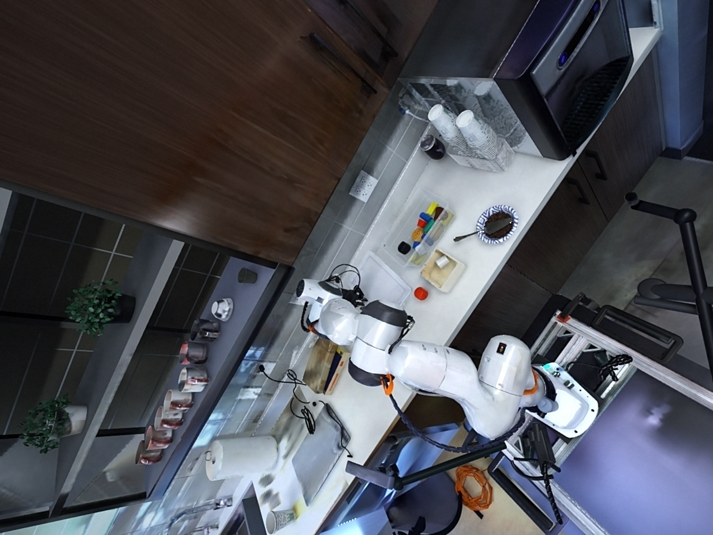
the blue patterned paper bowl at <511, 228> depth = 1.14 m
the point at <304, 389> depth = 1.77 m
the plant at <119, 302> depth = 0.87 m
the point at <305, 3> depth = 0.70 m
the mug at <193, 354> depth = 1.13 m
